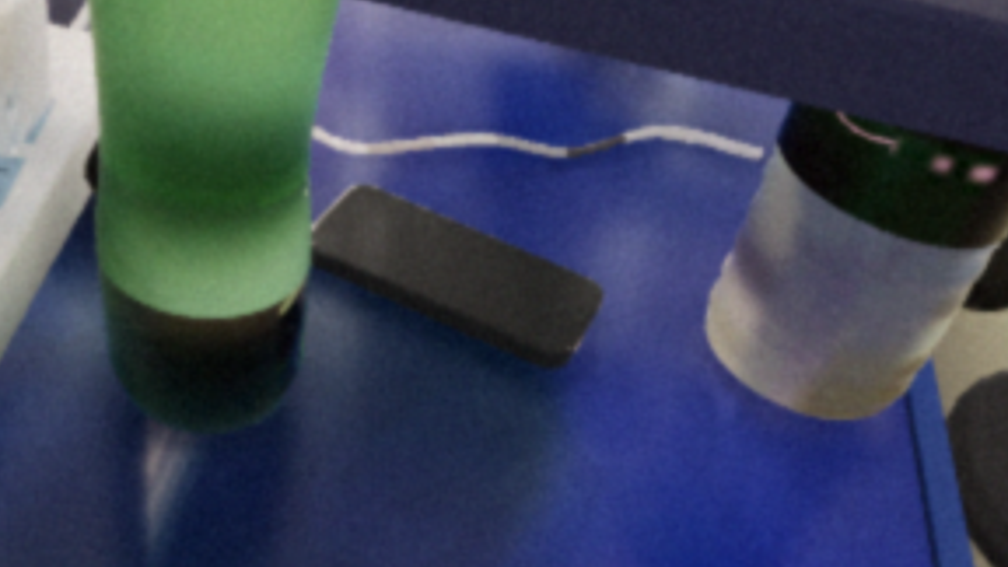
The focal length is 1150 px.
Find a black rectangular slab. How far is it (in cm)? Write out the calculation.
Pixel: (561, 302)
Endpoints: (322, 214), (586, 332)
Apparent span = sqrt((586 - 322)^2 + (332 - 214)^2) = 289 px
Real span: about 11.3 cm
Depth = focal length * real span / apparent span = 1150 * 11.3 / 289 = 45.0 cm
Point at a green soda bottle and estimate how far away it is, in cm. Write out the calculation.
Pixel: (187, 141)
Endpoints: (98, 179), (310, 200)
Apparent span = sqrt((310 - 98)^2 + (200 - 179)^2) = 213 px
Real span: about 5.8 cm
Depth = focal length * real span / apparent span = 1150 * 5.8 / 213 = 31.3 cm
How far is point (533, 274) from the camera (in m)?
0.445
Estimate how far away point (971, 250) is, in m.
0.367
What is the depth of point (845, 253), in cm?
37.3
